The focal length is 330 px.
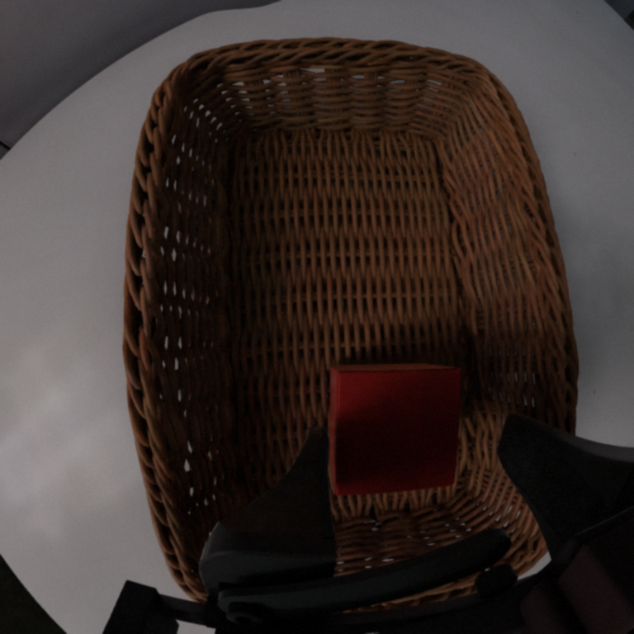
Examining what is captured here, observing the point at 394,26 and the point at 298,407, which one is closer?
the point at 298,407

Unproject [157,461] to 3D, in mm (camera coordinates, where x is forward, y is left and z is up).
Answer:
(109, 63, -57)

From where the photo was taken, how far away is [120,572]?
0.163m

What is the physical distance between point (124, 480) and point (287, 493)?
0.565 feet

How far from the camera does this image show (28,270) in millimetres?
178

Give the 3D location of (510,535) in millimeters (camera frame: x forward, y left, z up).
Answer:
(123, -102, -115)

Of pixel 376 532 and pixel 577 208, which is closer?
pixel 376 532

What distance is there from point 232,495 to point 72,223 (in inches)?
8.33

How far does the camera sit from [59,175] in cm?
18.4

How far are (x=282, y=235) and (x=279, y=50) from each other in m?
0.105

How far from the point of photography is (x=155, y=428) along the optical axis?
0.358 ft

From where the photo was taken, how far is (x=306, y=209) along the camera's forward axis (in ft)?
0.576

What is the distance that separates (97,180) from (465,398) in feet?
0.961

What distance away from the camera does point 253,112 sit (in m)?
0.165

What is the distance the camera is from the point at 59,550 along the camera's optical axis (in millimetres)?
160

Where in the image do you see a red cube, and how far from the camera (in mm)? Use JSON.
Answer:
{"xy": [387, 418], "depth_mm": 116}

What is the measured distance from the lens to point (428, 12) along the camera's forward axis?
212 mm

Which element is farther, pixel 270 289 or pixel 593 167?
pixel 593 167
